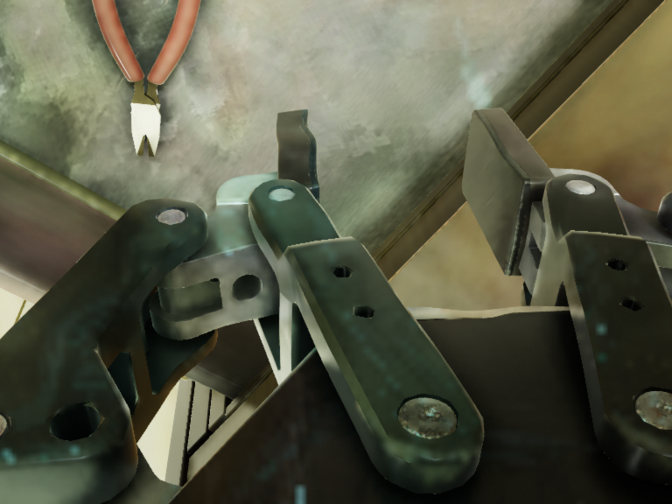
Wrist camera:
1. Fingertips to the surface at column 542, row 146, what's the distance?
0.077 metres.
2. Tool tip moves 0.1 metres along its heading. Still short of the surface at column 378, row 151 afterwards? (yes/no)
Yes.
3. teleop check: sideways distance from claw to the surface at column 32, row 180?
Left by 0.146 metres.
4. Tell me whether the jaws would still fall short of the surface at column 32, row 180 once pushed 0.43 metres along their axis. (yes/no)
No.
